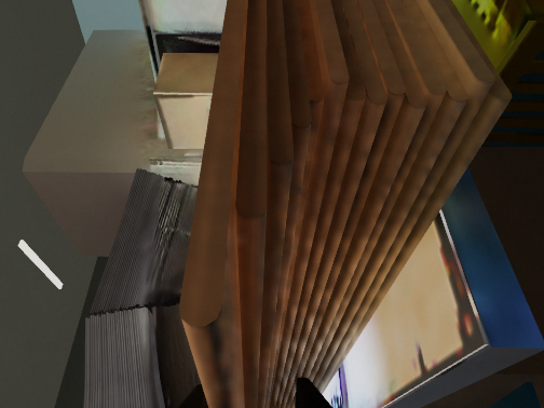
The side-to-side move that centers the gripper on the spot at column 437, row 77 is 5 cm to the right.
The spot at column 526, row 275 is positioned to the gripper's right.
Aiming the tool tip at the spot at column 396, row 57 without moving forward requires 4 cm to the right and 9 cm up.
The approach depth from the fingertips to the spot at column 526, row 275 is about 20 cm.
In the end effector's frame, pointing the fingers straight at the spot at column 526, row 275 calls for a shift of 22 cm to the right and 6 cm down.
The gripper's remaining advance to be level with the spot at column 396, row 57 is 5 cm.
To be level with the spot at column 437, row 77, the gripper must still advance 4 cm.
